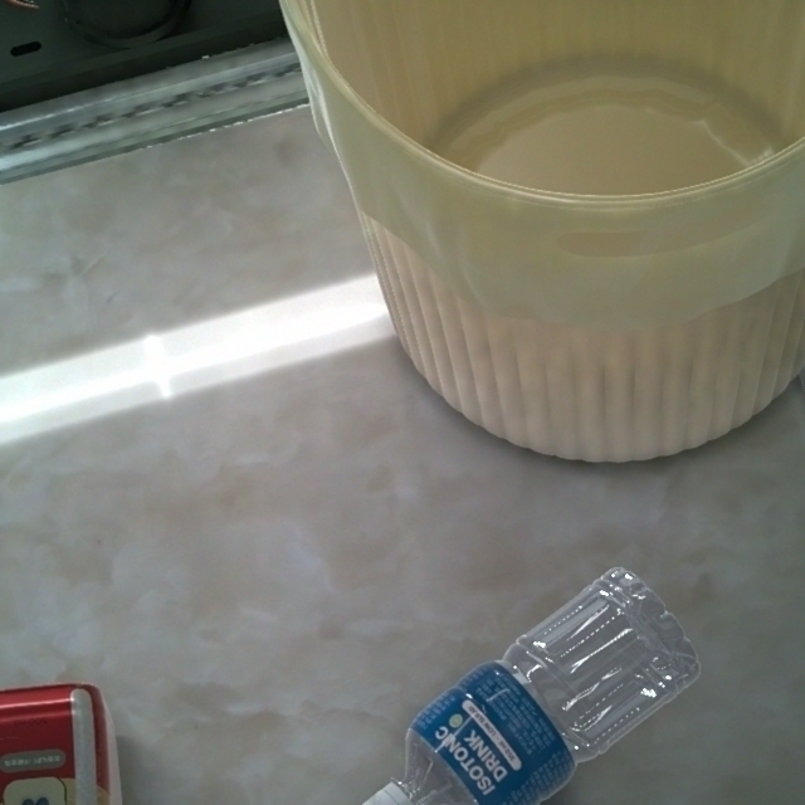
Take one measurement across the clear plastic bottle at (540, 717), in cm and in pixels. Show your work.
Real size ≈ 5.8 cm
Edge pixels: (494, 660), (577, 763)
Size in the image = √((577 − 494)² + (763 − 660)²) = 132 px
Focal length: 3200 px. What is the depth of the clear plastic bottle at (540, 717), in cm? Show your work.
Depth = focal length × real size / size in the image = 3200 × 5.8 / 132 = 140.6 cm
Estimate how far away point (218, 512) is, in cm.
149.8
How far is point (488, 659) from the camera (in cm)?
146.0
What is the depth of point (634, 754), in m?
1.437
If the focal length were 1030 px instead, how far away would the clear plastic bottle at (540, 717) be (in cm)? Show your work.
Depth = focal length × real size / size in the image = 1030 × 5.8 / 132 = 45.3 cm
